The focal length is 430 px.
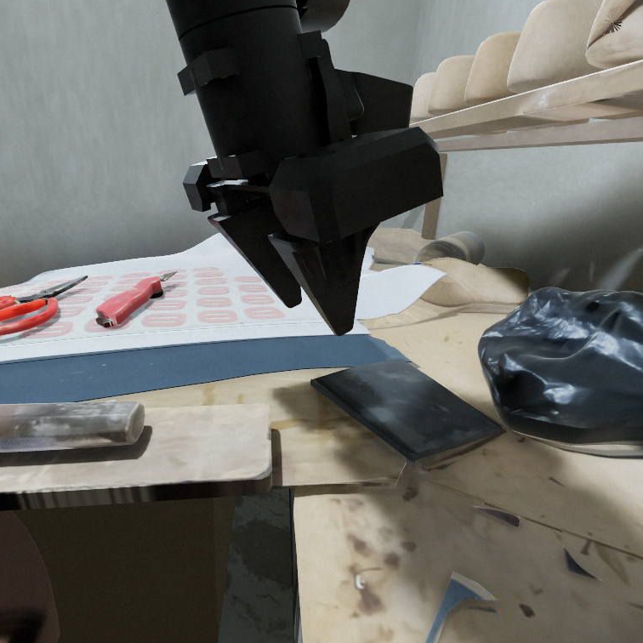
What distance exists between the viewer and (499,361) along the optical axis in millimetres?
389

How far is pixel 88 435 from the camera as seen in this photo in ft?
0.776

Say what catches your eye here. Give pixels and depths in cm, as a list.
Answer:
- black square slab (372, 396): 34.1 cm
- white sheet (299, 329): 46.9 cm
- dark blue sheet (239, 362): 38.9 cm
- red utility knife (146, 289): 49.5 cm

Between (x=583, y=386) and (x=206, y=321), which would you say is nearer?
(x=583, y=386)

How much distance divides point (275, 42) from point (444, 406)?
276 millimetres

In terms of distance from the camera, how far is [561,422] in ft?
0.993

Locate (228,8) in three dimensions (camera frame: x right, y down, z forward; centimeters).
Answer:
(-3.8, -12.7, 17.3)

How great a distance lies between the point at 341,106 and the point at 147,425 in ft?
0.718

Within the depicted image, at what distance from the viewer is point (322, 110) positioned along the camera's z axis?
0.675 ft

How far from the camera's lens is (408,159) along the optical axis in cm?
15.6

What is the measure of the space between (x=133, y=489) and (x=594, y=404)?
313mm

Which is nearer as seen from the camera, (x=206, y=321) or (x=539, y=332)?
(x=539, y=332)

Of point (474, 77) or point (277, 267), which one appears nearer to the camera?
point (277, 267)

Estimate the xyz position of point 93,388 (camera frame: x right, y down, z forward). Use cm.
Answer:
(-18.0, 5.3, 33.7)

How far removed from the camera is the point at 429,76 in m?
0.627

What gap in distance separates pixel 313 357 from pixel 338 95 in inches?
10.01

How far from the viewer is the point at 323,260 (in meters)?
0.209

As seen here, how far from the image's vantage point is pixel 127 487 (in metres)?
0.225
